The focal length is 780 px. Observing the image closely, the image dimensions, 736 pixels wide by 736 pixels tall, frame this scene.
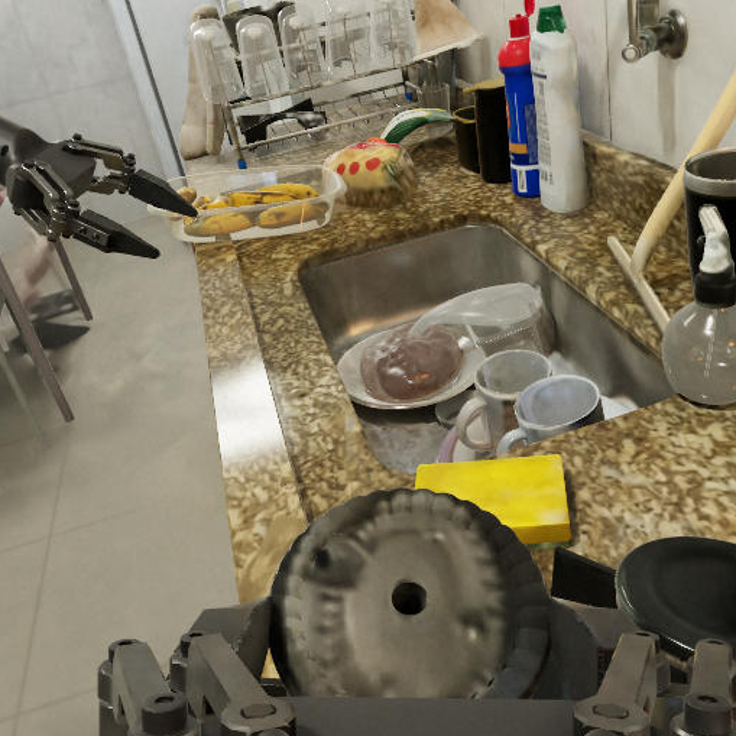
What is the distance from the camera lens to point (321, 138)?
160.8cm

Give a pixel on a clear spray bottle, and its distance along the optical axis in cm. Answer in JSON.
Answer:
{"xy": [712, 337], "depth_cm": 61.9}

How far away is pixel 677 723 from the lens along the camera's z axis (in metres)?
0.112

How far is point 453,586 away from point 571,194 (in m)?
0.920

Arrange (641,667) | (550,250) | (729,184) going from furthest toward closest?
(550,250) > (729,184) > (641,667)

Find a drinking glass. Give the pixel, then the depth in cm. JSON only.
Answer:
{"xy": [211, 36], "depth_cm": 129.3}

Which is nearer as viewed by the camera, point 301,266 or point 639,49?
point 639,49

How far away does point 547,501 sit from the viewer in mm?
567

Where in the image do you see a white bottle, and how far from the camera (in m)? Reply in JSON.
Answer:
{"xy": [557, 125], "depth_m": 1.009}

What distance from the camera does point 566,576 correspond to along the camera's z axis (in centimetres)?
46.0

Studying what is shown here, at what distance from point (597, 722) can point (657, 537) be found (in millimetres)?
474

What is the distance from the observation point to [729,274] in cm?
60.8

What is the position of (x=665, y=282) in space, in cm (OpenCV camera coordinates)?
(33.1, -9.5, 85.5)

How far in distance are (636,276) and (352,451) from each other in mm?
357

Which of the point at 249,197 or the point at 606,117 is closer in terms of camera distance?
the point at 606,117

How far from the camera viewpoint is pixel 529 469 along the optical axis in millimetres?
601

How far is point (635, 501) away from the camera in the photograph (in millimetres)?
583

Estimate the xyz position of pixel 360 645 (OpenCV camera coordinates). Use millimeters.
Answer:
(-2, 73, 207)

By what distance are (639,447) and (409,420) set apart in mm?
414

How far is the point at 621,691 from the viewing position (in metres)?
0.122
